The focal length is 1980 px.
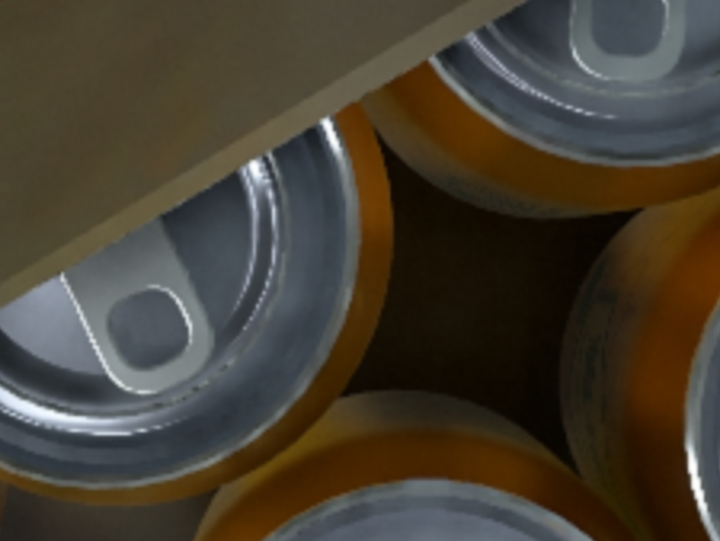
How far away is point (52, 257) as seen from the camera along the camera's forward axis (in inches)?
7.90

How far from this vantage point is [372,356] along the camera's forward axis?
311 mm

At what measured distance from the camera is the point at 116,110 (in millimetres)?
205

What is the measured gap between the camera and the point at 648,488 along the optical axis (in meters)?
0.232

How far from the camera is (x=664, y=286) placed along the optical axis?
0.235 meters

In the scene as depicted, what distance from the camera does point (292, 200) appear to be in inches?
8.69

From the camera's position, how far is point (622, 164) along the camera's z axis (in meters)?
0.218

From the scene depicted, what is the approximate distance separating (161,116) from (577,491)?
6.8 cm

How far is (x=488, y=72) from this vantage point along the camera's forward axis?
0.222 m

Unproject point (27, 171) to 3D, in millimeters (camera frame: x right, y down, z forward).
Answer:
(-34, -10, 204)

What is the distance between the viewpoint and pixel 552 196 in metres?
0.234

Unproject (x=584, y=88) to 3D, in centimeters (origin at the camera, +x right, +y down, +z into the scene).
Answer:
(2.5, -2.0, 22.1)

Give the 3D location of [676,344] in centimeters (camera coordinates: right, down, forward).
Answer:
(3.7, 0.8, 22.7)
